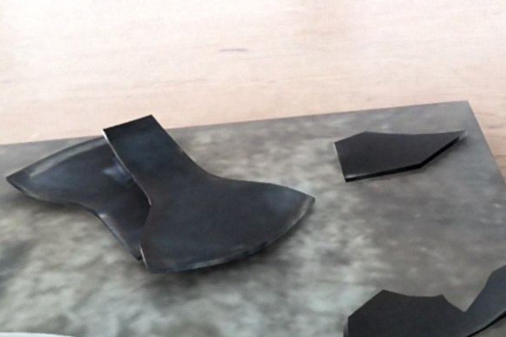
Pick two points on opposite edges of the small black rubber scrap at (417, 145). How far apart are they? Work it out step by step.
Real span ≈ 4.7 cm
Edge pixels: (338, 160), (463, 137)
Span in pixels = √((463 - 338)² + (160 - 137)²) = 127 px
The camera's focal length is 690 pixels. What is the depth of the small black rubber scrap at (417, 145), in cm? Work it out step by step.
Distance from the camera = focal length × real span / span in pixels = 690 × 4.7 / 127 = 25.5 cm
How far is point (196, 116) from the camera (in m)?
0.323
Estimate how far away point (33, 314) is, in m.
0.190
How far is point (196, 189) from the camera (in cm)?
22.8
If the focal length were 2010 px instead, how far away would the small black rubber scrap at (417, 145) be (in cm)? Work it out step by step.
Distance from the camera = focal length × real span / span in pixels = 2010 × 4.7 / 127 = 74.4 cm
